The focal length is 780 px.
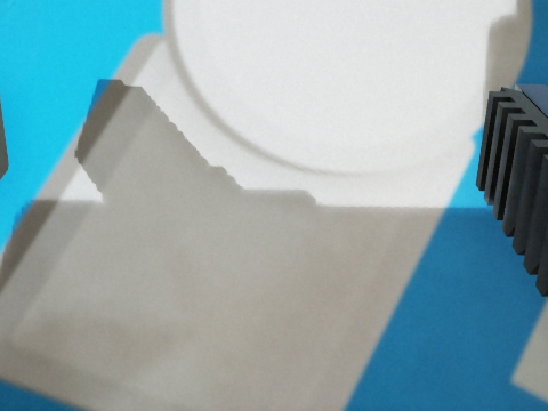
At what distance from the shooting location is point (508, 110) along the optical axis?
0.285ft

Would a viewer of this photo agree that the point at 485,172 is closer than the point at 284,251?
Yes

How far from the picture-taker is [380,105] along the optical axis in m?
0.126

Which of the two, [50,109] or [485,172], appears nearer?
[485,172]

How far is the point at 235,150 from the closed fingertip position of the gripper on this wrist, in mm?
28

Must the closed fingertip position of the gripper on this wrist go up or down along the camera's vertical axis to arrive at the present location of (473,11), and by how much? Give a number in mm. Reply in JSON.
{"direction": "up", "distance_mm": 23}

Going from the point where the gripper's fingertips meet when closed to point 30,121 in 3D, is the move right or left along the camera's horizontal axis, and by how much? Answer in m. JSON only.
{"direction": "left", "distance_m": 0.035}

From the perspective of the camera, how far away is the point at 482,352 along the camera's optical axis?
117 mm

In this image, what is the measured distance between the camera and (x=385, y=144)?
12.5 cm

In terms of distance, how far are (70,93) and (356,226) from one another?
51 mm

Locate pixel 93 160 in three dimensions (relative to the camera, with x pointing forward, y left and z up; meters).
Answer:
(0.123, 0.029, 0.007)

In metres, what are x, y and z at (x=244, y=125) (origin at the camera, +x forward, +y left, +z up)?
(0.125, 0.005, 0.013)

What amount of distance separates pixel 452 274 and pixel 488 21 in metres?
0.043

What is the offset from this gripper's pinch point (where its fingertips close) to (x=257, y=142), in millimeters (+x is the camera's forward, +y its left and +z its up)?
(28, -1, 1)

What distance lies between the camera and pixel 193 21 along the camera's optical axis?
0.425 ft

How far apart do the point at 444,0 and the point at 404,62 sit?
1.3cm

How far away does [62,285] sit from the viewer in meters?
0.118

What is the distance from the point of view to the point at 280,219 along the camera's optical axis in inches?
4.77

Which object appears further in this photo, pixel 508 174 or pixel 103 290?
pixel 103 290

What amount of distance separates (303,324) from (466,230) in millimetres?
29

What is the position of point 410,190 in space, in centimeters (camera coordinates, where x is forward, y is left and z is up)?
(12.3, -2.1, 0.2)

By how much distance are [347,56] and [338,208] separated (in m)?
0.026

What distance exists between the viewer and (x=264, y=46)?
0.422 feet

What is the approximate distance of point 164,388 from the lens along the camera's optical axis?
4.51 inches

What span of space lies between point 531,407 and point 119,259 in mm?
65
